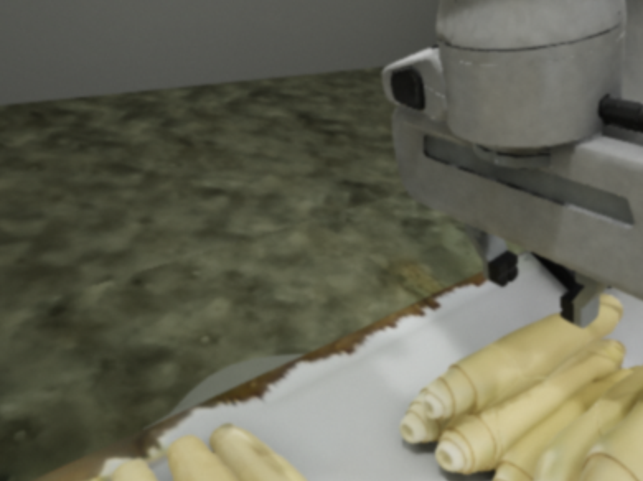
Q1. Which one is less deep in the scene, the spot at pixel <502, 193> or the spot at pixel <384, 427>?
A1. The spot at pixel <502, 193>

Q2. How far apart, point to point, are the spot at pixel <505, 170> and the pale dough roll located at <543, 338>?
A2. 124 mm

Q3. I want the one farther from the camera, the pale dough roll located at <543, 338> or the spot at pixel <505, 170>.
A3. The pale dough roll located at <543, 338>

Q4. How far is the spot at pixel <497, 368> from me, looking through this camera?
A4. 354 mm

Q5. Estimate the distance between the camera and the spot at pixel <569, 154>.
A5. 271 mm

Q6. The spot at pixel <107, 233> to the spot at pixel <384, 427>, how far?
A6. 1827 mm

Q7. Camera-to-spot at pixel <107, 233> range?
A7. 2056 mm

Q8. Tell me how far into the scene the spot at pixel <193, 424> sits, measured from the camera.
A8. 370 mm

